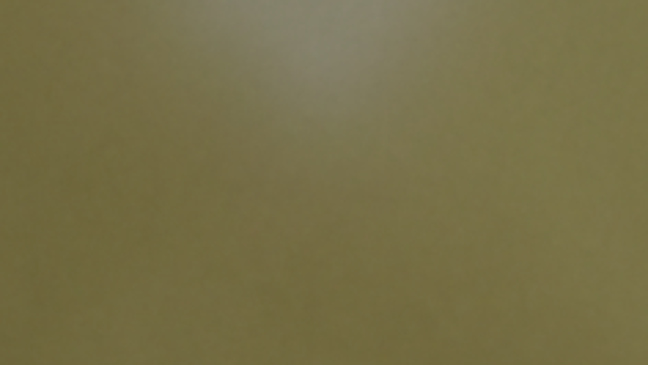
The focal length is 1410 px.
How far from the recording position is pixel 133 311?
0.113 m

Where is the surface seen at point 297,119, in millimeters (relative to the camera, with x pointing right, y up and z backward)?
(-2, 5, -111)

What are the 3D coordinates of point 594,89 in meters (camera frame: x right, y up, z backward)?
(0.021, 0.007, -0.111)

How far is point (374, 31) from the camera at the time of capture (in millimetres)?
109

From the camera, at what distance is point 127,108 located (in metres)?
0.110

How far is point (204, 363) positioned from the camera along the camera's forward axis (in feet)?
0.376

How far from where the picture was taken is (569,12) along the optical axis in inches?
4.32

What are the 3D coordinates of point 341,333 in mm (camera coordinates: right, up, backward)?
(1, -12, -115)

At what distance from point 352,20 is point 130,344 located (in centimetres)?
3.2

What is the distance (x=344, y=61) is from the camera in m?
0.110

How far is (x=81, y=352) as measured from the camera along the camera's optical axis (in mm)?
114

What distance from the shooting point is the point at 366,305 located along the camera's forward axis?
0.114m

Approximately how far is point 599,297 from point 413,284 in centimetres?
1.5

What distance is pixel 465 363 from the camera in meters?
0.116

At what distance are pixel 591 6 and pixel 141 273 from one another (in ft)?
0.135
